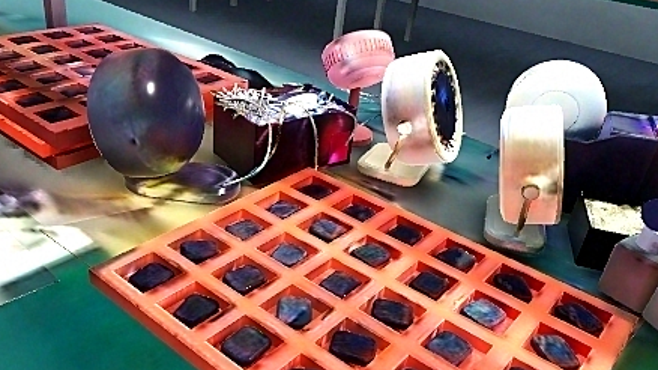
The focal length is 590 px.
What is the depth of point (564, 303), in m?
0.63
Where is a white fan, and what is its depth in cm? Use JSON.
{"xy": [505, 227], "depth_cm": 74.6}
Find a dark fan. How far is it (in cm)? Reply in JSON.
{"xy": [143, 118], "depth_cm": 68.3}
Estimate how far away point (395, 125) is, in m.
0.79
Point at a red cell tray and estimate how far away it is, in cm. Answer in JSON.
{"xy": [65, 131], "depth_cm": 77.3}
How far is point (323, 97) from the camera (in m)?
0.91
